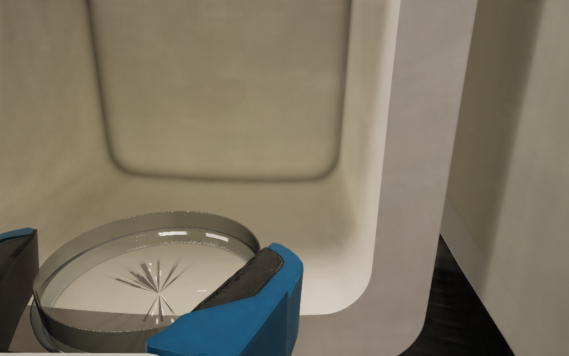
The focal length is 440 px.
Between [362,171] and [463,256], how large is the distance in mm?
73

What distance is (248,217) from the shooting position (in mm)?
322

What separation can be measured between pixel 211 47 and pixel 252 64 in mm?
36

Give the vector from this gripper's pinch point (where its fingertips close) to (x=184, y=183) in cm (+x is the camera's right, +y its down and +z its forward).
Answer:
(-3.3, -3.1, 18.6)

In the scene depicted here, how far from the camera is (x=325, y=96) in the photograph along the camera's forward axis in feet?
1.189

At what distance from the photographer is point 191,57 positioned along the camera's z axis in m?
0.355

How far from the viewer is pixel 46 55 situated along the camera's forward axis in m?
0.290

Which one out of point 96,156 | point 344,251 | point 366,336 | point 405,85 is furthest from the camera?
point 96,156

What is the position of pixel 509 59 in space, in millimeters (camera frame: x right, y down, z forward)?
(99, -52, 193)

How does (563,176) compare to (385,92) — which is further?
(385,92)

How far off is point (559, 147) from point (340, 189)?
0.189m

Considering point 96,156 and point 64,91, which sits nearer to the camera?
point 64,91

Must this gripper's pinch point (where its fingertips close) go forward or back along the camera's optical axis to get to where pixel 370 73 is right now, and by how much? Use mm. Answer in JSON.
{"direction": "forward", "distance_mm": 31}

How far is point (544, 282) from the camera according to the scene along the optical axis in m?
0.160

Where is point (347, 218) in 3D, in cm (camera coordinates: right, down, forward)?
(4.1, 2.7, 28.5)

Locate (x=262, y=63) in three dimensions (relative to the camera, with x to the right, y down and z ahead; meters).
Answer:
(-0.018, -0.093, 0.355)

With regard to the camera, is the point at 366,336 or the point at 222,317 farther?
the point at 366,336

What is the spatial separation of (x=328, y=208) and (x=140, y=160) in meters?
0.177

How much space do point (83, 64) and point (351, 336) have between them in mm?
281

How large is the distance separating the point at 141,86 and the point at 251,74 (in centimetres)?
9.3

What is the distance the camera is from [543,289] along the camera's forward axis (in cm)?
16.0

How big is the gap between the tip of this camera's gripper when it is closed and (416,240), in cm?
11.6

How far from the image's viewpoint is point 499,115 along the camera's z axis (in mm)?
201

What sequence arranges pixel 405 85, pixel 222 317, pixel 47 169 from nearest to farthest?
pixel 222 317 → pixel 405 85 → pixel 47 169

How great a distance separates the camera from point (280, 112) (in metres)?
0.368

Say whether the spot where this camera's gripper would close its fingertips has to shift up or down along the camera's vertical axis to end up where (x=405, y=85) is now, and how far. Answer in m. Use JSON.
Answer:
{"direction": "up", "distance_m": 0.073}

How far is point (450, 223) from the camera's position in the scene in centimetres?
26.5
